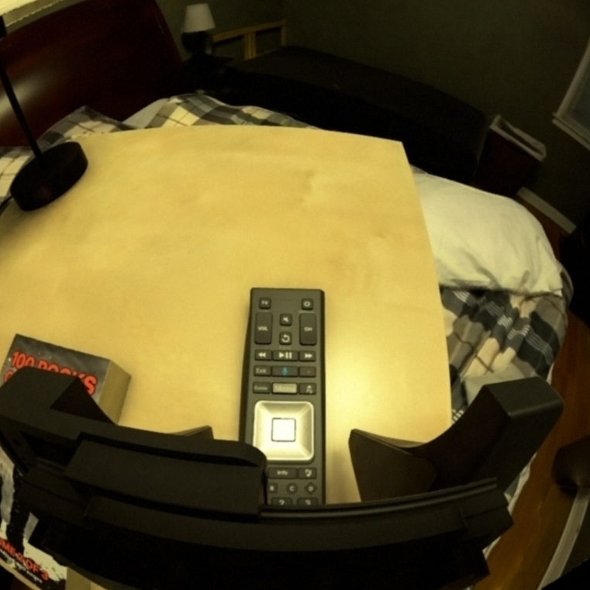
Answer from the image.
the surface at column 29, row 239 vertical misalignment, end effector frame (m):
0.08 up
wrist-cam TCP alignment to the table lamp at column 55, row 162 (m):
0.30 to the left and 0.17 up
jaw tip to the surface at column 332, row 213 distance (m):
0.20
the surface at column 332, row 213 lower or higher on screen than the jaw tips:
higher
